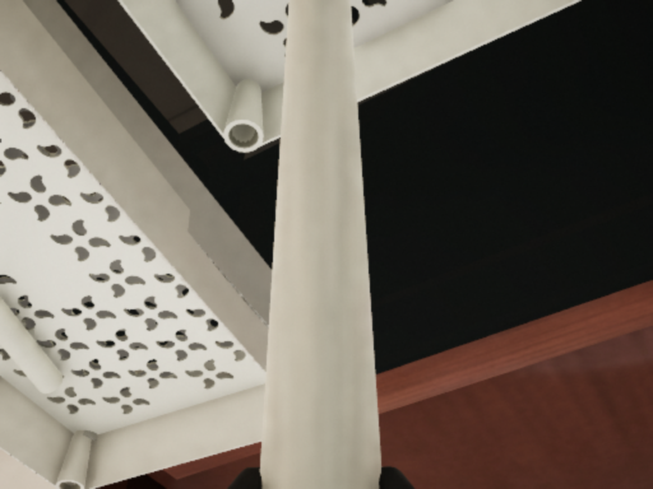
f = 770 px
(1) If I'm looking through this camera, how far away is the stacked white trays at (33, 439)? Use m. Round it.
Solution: About 0.51 m.
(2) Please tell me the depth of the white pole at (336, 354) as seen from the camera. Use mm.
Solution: About 110 mm.
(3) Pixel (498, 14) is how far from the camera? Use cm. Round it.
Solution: About 34 cm.
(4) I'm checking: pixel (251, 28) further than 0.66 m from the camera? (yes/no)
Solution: No.
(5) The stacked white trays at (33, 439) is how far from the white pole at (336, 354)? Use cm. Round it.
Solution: About 46 cm.
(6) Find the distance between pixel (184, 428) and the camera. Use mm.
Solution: About 516 mm.
